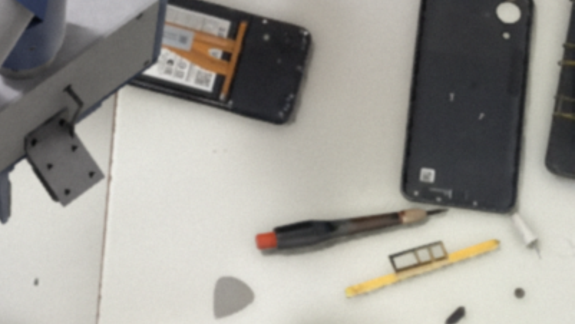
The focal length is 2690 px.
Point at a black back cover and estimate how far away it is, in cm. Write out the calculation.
Position in the image: (461, 35)
Edges: (410, 90), (526, 102)
Apparent size = √((526 − 410)² + (102 − 90)²) = 117 px
Real size ≈ 7.9 cm
Distance = focal length × real size / apparent size = 2690 × 7.9 / 117 = 181.6 cm
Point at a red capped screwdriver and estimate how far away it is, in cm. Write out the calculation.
Position in the image: (283, 240)
Edges: (255, 242), (448, 210)
Apparent size = √((448 − 255)² + (242 − 210)²) = 196 px
Real size ≈ 13.3 cm
Distance = focal length × real size / apparent size = 2690 × 13.3 / 196 = 182.5 cm
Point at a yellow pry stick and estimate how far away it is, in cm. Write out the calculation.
Position in the image: (350, 293)
Edges: (345, 293), (500, 242)
Apparent size = √((500 − 345)² + (293 − 242)²) = 163 px
Real size ≈ 11.0 cm
Distance = focal length × real size / apparent size = 2690 × 11.0 / 163 = 181.5 cm
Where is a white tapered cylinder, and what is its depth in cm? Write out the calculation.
Position in the image: (519, 227)
Edges: (514, 213), (539, 254)
Apparent size = √((539 − 514)² + (254 − 213)²) = 48 px
Real size ≈ 3.2 cm
Distance = focal length × real size / apparent size = 2690 × 3.2 / 48 = 179.3 cm
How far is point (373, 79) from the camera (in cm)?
182.2
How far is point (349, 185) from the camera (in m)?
1.789
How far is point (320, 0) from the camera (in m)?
1.843
